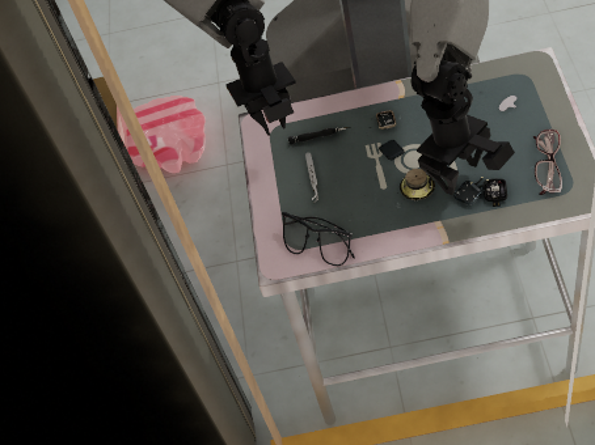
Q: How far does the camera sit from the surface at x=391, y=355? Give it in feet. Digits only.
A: 7
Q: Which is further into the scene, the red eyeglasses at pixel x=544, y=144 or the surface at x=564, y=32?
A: surface at x=564, y=32
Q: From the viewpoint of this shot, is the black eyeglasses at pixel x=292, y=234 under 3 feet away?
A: No
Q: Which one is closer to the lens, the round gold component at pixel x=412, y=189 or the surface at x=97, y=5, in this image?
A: round gold component at pixel x=412, y=189
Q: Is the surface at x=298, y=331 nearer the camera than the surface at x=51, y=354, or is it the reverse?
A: surface at x=51, y=354
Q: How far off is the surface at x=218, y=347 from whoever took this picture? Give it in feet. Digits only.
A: 6
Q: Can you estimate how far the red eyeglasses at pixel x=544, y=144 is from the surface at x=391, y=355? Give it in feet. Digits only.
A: 2
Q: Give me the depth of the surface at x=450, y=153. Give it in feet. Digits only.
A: 5
